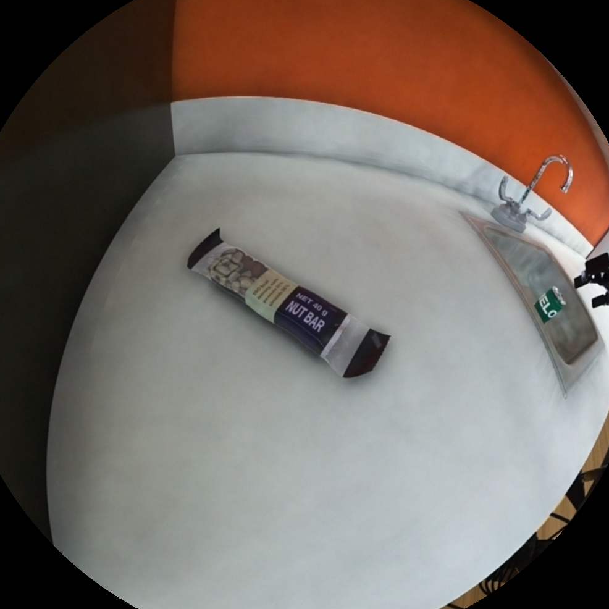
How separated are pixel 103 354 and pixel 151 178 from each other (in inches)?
10.40

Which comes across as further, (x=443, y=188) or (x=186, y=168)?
(x=443, y=188)

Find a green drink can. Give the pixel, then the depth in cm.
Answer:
[555, 297], 31.2 cm

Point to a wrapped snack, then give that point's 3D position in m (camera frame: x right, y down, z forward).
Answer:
(340, 329), at (0.023, 0.016, 0.149)

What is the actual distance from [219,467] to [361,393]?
0.099m

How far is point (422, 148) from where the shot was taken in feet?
1.217

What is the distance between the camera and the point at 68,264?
0.124 meters

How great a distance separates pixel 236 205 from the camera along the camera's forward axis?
24.6 centimetres

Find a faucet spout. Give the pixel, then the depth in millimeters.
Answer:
[522, 200], 367 millimeters

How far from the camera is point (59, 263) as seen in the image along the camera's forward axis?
11.3 cm

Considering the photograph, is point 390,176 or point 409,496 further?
point 390,176

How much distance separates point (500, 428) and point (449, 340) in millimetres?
97

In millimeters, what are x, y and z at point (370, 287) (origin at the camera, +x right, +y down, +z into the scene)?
(58, -15, 202)

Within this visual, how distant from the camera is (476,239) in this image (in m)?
0.312

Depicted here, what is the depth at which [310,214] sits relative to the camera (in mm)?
255

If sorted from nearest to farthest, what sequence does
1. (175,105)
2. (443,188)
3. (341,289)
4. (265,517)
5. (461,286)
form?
(265,517) < (341,289) < (461,286) < (175,105) < (443,188)

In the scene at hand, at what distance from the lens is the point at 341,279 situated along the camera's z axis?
20.2 cm

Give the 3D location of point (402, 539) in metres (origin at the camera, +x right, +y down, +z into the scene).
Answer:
(0.061, 0.146, 0.087)

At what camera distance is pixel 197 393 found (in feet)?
0.423

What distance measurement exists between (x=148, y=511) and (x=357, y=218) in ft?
1.069
